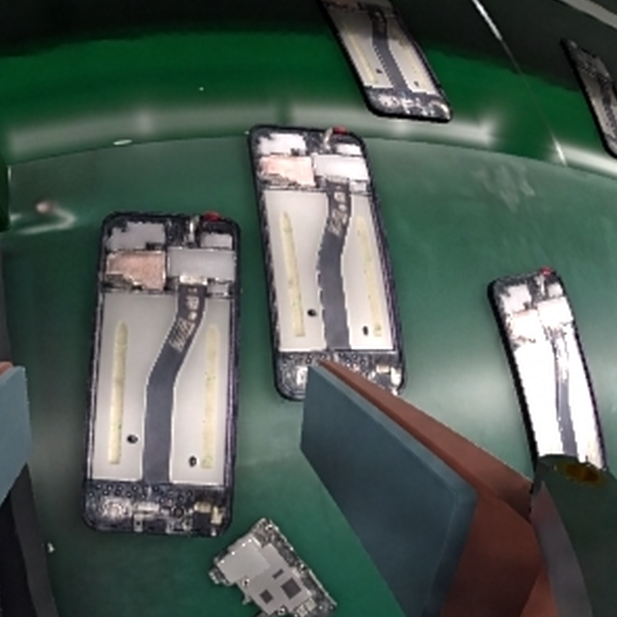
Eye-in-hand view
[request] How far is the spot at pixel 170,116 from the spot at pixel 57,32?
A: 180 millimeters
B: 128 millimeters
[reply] B
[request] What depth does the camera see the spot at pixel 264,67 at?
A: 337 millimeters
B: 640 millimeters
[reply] A
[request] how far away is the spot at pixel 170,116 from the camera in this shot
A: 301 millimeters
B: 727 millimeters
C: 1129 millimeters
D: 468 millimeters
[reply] A
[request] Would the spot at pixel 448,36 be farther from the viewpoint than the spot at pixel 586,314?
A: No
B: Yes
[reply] B
